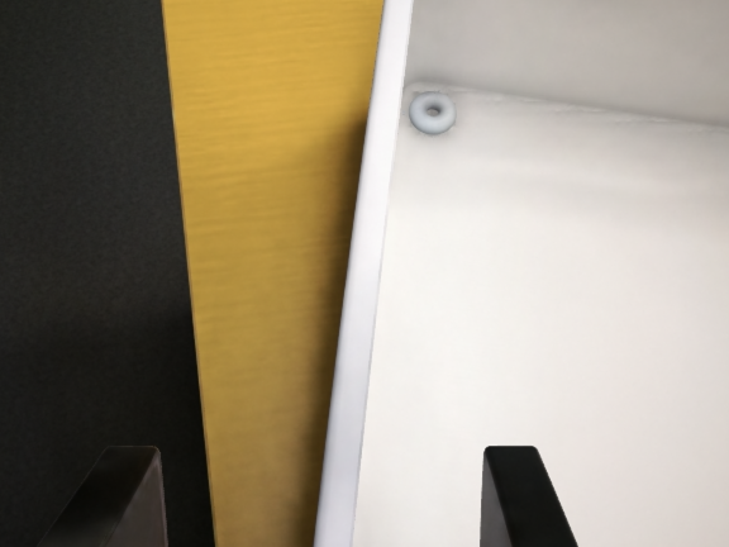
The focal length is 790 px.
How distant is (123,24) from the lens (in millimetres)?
1239

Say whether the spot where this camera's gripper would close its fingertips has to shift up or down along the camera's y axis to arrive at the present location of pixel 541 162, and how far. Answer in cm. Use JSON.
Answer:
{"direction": "up", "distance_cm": 8.1}

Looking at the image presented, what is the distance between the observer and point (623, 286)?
0.323 meters

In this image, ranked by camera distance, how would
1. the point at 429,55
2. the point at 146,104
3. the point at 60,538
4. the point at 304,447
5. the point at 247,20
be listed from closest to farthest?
the point at 60,538 < the point at 304,447 < the point at 429,55 < the point at 247,20 < the point at 146,104

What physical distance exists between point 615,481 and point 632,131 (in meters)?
0.159

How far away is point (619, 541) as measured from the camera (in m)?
0.286

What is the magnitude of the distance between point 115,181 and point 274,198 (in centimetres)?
86.9

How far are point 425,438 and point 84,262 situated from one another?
897mm

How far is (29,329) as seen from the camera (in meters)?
1.057

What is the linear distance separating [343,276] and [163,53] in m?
1.004

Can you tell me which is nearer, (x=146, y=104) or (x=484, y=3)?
(x=484, y=3)

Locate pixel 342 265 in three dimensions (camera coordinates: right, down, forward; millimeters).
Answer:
(-9, -3, 331)

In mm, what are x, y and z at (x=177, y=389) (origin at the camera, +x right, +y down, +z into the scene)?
(-245, 152, 1042)

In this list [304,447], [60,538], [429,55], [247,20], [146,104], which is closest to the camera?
[60,538]

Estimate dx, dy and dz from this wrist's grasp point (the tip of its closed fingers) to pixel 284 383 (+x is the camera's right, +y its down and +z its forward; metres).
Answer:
(-0.026, 0.010, 0.200)

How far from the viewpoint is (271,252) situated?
1.085ft

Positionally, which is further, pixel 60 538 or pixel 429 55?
pixel 429 55

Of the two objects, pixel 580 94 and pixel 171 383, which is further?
pixel 171 383

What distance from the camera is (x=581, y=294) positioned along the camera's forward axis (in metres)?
0.321

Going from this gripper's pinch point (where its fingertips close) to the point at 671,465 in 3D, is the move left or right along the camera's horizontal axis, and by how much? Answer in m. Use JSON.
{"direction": "right", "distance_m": 0.121}

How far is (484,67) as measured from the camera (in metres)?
0.344

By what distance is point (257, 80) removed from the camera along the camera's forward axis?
14.18 inches

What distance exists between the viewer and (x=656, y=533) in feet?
0.945

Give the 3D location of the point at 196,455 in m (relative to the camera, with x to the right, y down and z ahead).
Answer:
(-0.214, 0.232, 1.014)

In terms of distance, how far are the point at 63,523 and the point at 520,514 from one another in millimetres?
51

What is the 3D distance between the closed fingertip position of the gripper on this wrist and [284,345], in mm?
207

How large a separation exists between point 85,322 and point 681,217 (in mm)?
892
